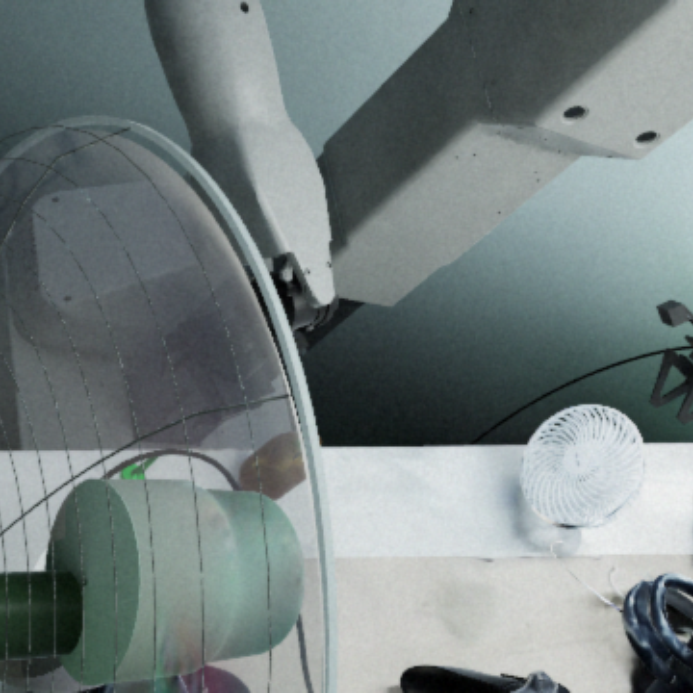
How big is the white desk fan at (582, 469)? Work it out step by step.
Physical span ≈ 21.9 cm
Edges: (521, 531), (631, 421)
Span in pixels = √((631 - 521)² + (531 - 421)²) = 156 px
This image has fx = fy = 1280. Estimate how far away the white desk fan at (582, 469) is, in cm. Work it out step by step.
Depth = focal length × physical span / span in pixels = 1280 × 21.9 / 156 = 179.7 cm
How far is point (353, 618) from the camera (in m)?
1.509
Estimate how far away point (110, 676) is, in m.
0.856
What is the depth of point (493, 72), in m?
1.451
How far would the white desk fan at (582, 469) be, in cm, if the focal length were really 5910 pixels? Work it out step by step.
Depth = focal length × physical span / span in pixels = 5910 × 21.9 / 156 = 829.7 cm
